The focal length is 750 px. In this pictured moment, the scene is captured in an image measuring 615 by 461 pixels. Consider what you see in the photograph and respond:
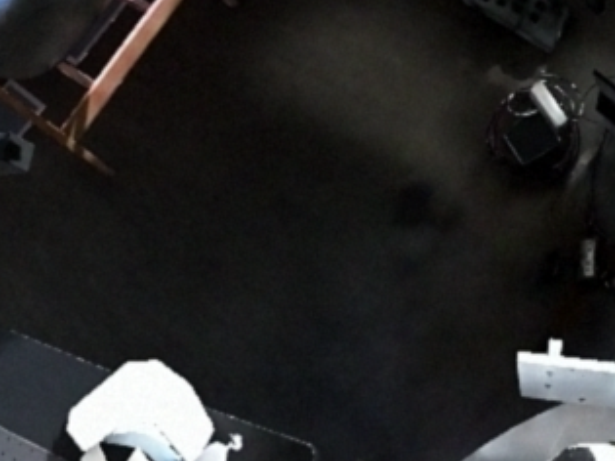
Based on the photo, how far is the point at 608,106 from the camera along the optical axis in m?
1.603

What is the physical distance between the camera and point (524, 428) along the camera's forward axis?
979mm

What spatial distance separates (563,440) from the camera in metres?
0.958

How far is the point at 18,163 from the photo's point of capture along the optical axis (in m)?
0.691
